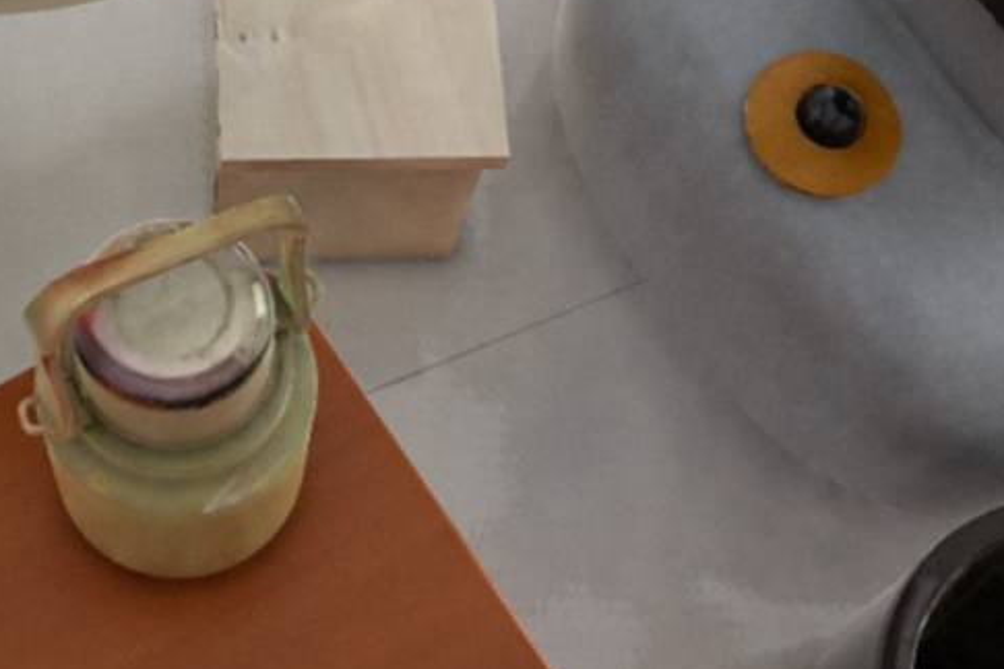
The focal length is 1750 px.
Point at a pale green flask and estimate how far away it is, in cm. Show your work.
Position in the image: (135, 511)
Endpoints: (49, 456), (313, 357)
Size in pixels = sqrt((313 - 49)^2 + (456 - 357)^2) = 282 px
Real size: about 10.3 cm
Distance = focal length * real size / size in pixels = 1750 * 10.3 / 282 = 63.9 cm
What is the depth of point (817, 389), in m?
1.085
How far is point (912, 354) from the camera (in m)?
1.023
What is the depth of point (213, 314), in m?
0.573
